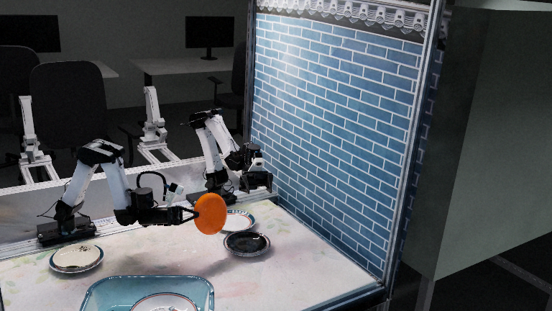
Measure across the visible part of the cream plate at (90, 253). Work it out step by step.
Physical span ≈ 15.1 cm
Opposite edges: (53, 256), (99, 256)
Apparent span = 99 − 53 = 46 px
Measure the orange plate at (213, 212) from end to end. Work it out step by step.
Physical span ≈ 14.9 cm
Opposite edges: (210, 192), (210, 234)
Apparent span = 234 − 192 = 42 px
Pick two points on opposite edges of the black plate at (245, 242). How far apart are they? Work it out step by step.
Physical span ≈ 15.2 cm
Opposite edges: (226, 242), (266, 242)
Apparent span = 266 − 226 = 40 px
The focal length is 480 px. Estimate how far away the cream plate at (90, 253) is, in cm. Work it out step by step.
Distance = focal length × physical span ÷ apparent span = 480 × 15.1 ÷ 46 = 157.6 cm
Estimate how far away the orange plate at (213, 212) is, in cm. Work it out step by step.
Distance = focal length × physical span ÷ apparent span = 480 × 14.9 ÷ 42 = 170.3 cm
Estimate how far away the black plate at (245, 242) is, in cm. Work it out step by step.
Distance = focal length × physical span ÷ apparent span = 480 × 15.2 ÷ 40 = 182.4 cm
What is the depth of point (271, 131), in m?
2.242
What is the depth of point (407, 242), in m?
1.908
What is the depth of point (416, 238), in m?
1.863
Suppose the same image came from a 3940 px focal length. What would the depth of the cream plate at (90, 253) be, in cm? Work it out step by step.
Distance = focal length × physical span ÷ apparent span = 3940 × 15.1 ÷ 46 = 1293.3 cm
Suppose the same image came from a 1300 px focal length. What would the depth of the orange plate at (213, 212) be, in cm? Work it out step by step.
Distance = focal length × physical span ÷ apparent span = 1300 × 14.9 ÷ 42 = 461.2 cm
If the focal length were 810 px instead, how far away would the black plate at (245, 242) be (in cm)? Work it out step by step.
Distance = focal length × physical span ÷ apparent span = 810 × 15.2 ÷ 40 = 307.8 cm
